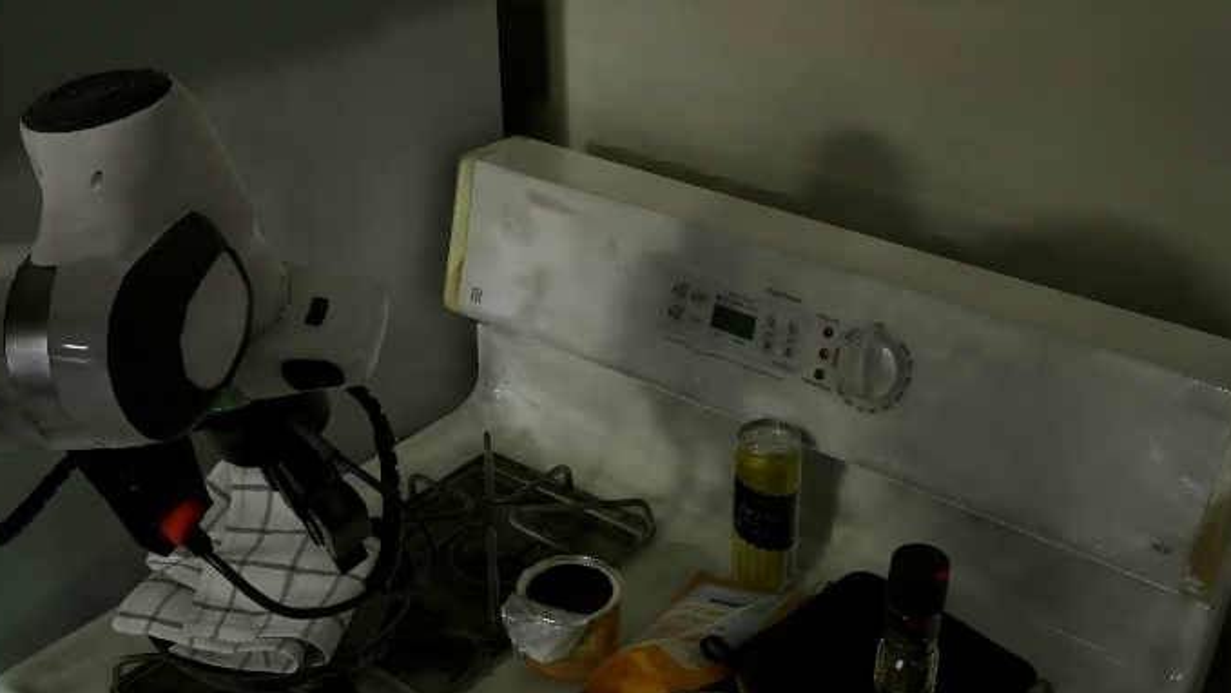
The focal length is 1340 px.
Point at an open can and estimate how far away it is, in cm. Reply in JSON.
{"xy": [561, 644], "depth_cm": 103.6}
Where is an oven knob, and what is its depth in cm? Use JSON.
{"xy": [867, 363], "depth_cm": 105.6}
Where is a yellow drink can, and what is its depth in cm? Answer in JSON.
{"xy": [767, 532], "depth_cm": 112.5}
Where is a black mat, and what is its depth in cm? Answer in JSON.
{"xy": [820, 673], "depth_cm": 99.9}
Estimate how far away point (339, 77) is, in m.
1.175
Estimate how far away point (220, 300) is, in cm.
61.8
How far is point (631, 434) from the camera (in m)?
1.312
